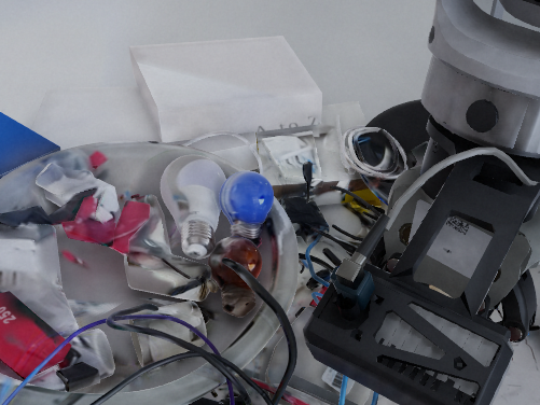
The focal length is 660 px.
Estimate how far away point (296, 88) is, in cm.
71.0
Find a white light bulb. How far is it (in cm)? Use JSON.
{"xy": [193, 177], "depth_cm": 57.9}
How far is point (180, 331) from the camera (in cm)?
49.6
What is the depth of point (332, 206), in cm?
68.1
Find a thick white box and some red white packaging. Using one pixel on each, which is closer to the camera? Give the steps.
Thick white box: at (212, 71), depth ≈ 72.9 cm
Red white packaging: at (96, 191), depth ≈ 59.4 cm
Comparison: 59.4 < 72.9
Answer: red white packaging
